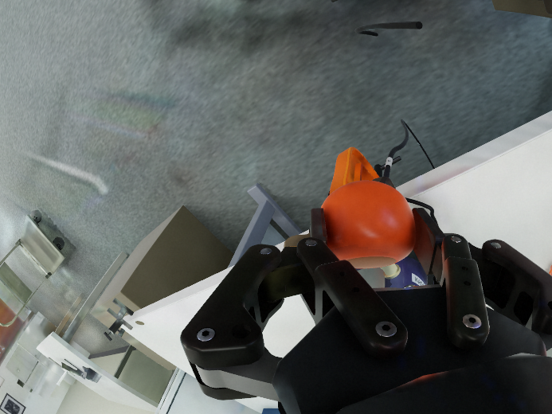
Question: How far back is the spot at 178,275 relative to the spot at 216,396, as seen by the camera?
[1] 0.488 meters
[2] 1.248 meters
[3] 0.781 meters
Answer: 2

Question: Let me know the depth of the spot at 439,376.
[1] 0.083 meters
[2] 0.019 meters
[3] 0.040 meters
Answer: 3

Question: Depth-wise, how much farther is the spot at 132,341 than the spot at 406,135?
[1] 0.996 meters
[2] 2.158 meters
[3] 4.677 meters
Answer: 1

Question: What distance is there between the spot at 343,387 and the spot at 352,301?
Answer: 0.026 meters

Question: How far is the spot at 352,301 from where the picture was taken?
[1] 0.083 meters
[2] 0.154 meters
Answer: 1

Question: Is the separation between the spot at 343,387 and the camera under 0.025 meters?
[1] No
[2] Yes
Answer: 1

